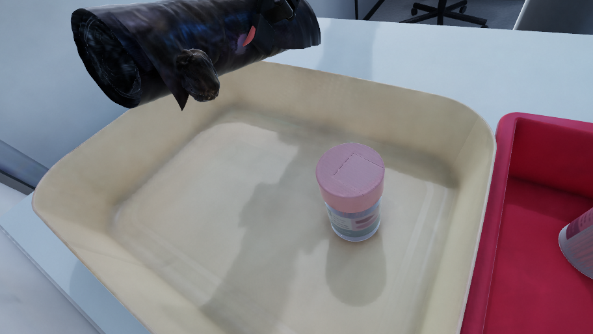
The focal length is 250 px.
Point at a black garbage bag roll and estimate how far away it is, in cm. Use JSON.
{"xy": [134, 72], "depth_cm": 13.0}
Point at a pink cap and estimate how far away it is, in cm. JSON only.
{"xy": [343, 178], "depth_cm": 17.4}
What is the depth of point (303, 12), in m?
0.205
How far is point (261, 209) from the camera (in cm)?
26.4
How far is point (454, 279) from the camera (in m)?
0.149
